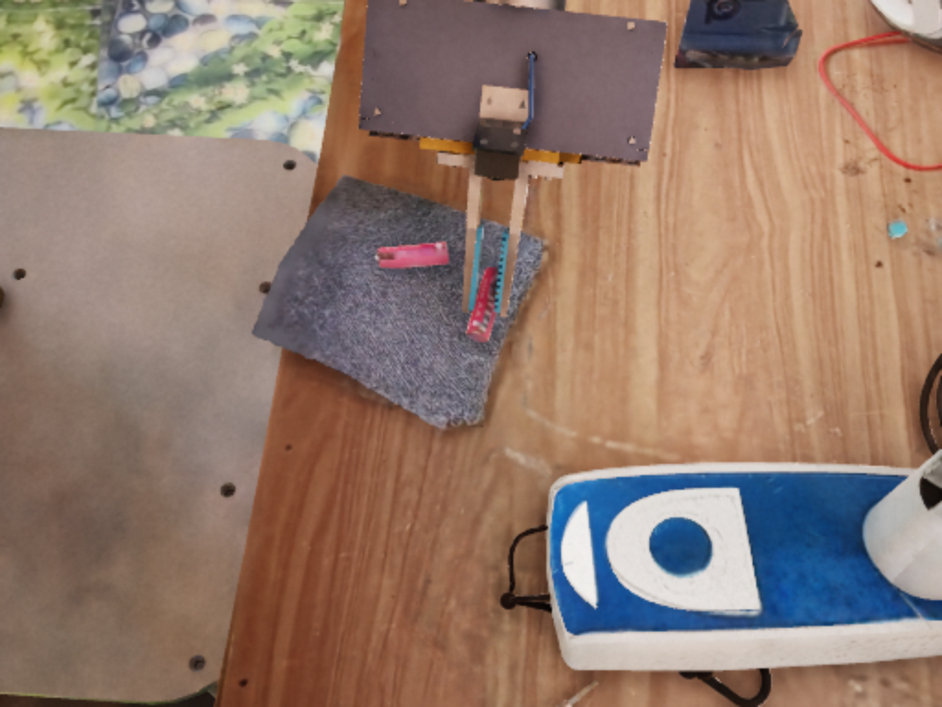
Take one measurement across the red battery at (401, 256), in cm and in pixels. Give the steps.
True span ≈ 4.5 cm
Edges: (375, 259), (446, 252)
Apparent span = √((446 - 375)² + (259 - 252)²) = 71 px
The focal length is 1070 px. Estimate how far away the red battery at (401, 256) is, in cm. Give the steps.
Distance from the camera = focal length × true span / apparent span = 1070 × 4.5 / 71 = 67.8 cm
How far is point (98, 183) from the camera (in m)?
1.02
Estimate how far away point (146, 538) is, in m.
0.85
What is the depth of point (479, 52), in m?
0.57
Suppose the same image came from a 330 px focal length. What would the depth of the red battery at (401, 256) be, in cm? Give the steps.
Distance from the camera = focal length × true span / apparent span = 330 × 4.5 / 71 = 20.9 cm
